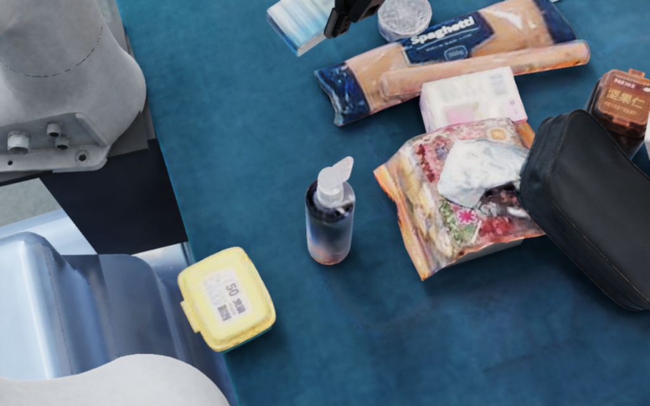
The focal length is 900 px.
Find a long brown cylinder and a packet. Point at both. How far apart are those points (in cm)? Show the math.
Long brown cylinder: pixel (573, 57), depth ~ 99.4 cm
Packet: pixel (460, 170), depth ~ 84.5 cm
Difference in the image plane ~ 19.7 cm
Depth difference = 99.4 - 84.5 = 14.9 cm
Total distance = sqrt(difference in the image plane**2 + depth difference**2) = sqrt(19.7**2 + 14.9**2) = 24.7 cm
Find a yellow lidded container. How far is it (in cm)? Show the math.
Position in the image: (239, 305)
Opposite edges: (204, 258), (246, 342)
Apparent size = sqrt((246 - 204)**2 + (342 - 258)**2) = 94 px
Physical size ~ 9.3 cm
Depth = focal length * physical size / apparent size = 900 * 9.3 / 94 = 89.0 cm
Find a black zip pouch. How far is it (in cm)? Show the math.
Position in the image: (603, 233)
Opposite edges: (559, 248), (643, 172)
Apparent size = sqrt((643 - 559)**2 + (248 - 172)**2) = 113 px
Physical size ~ 11.4 cm
Depth = focal length * physical size / apparent size = 900 * 11.4 / 113 = 90.8 cm
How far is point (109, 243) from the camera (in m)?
1.25
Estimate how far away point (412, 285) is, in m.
0.93
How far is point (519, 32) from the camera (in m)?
1.02
